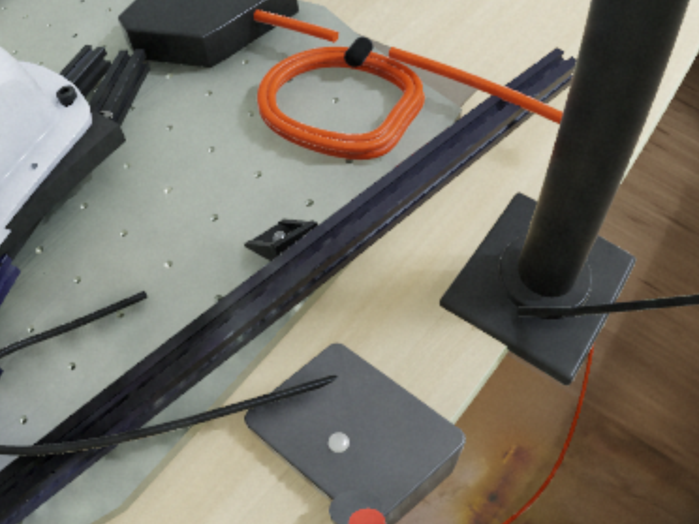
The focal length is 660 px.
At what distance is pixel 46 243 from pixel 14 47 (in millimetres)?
239

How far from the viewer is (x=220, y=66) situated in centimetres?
45.8

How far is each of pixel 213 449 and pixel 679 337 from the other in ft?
3.944

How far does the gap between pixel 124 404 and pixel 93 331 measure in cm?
6.6

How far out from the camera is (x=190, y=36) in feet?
1.421

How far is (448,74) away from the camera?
408 mm

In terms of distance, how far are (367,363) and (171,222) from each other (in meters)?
0.147

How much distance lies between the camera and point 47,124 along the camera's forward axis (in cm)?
36.8

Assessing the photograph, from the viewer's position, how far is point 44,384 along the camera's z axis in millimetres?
323

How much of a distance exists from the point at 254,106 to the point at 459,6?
203 millimetres

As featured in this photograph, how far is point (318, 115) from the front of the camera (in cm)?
42.4

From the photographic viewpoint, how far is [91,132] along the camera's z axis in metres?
0.373

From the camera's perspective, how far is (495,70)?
0.463 meters

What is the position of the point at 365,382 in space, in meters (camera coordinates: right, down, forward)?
(0.008, 0.059, 0.318)

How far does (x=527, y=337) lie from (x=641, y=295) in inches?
43.34

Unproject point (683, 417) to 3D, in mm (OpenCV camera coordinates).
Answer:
(660, 282, 1147)

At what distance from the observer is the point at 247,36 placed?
461 millimetres

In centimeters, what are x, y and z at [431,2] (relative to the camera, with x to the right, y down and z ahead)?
(7.1, -21.4, 51.4)
